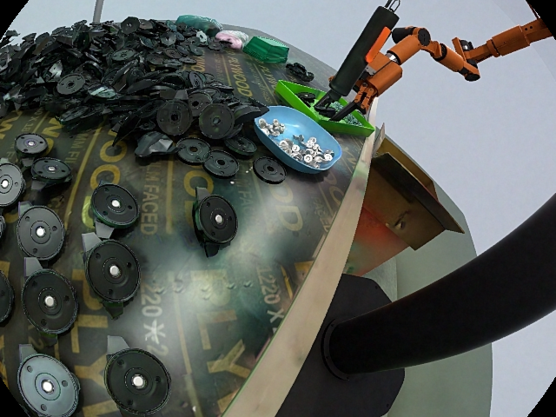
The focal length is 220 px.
The black cover near (263, 161) is at a depth of 28.0 cm.
Pixel (417, 381) is at a depth of 91.7 cm.
Pixel (305, 306) is at a depth of 18.5 cm.
The open cardboard carton near (412, 216) is at a depth of 79.7 cm.
Pixel (312, 307) is at a depth of 18.6 cm.
Pixel (102, 172) is at a depth of 17.1 cm.
The distance from the camera to pixel (327, 224) is 26.9 cm.
The camera is separated from pixel (158, 265) by 15.3 cm.
